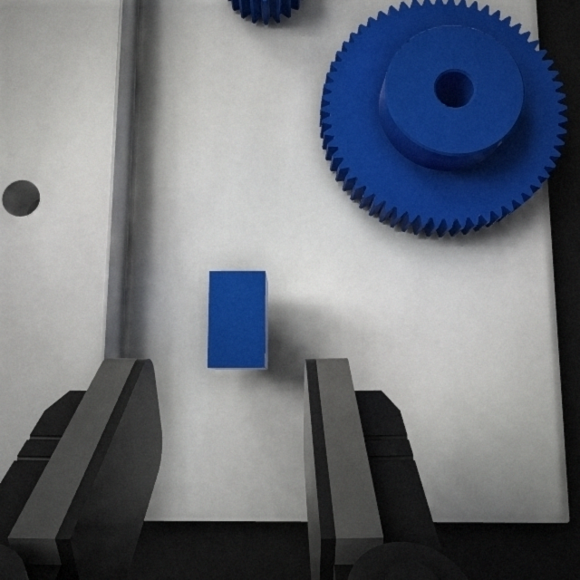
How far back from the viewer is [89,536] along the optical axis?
6.9cm

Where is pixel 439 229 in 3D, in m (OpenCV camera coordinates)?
(0.039, -0.016, 0.155)

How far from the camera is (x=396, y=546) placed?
2.40 inches

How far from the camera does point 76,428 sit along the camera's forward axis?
7.9 cm

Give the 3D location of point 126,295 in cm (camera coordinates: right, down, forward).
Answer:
(-4.2, 0.2, 15.6)

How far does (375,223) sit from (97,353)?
3.05 inches

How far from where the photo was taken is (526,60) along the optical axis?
155mm

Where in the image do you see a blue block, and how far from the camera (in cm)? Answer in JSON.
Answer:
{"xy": [227, 318], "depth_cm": 12.9}

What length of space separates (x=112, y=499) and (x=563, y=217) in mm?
141

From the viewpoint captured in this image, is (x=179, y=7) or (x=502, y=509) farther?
(x=179, y=7)

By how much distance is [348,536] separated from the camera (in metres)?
0.063

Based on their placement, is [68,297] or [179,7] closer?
[68,297]

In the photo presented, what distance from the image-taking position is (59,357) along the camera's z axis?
0.459ft

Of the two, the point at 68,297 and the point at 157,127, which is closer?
the point at 68,297

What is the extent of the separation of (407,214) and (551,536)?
9.0 cm

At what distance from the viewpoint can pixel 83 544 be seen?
6.7cm

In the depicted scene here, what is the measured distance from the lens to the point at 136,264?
0.516 feet

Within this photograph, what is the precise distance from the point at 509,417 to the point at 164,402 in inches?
3.43
